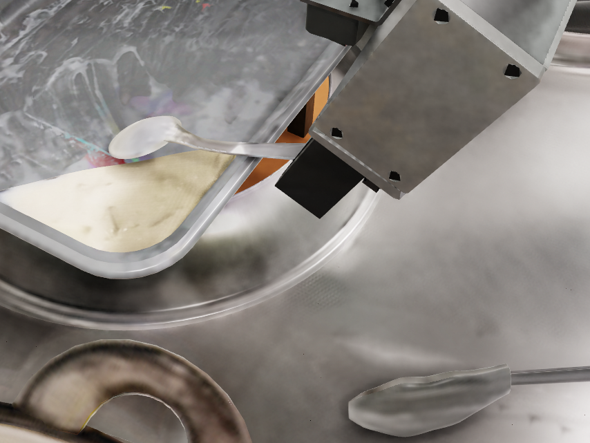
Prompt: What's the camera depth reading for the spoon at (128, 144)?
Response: Around 17.7 in.

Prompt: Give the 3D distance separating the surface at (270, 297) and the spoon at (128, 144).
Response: I'd say 5.0 in.

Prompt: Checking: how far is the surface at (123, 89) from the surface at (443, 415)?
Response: They're about 11.3 in apart.

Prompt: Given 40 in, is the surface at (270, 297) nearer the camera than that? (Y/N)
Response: Y.

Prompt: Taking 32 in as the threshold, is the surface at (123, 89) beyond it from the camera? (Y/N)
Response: N.

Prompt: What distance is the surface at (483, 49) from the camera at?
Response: Roughly 8.9 in.

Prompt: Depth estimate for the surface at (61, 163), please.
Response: Roughly 18.3 in from the viewpoint.

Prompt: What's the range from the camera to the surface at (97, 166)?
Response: 18.3 in.

